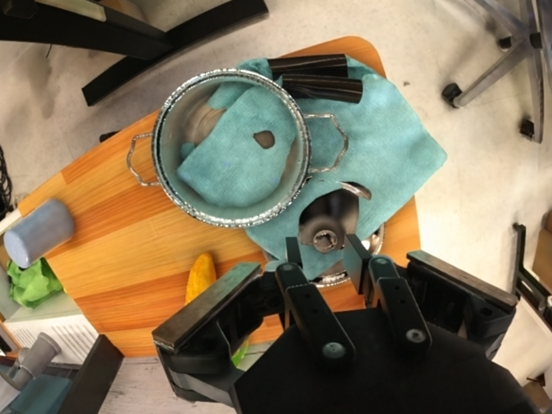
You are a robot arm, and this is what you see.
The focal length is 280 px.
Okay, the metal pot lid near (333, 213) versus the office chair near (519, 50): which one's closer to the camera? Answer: metal pot lid
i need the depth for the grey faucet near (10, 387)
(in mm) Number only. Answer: 163
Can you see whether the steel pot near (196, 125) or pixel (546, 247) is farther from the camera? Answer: pixel (546, 247)
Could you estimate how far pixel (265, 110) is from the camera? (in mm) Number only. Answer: 168
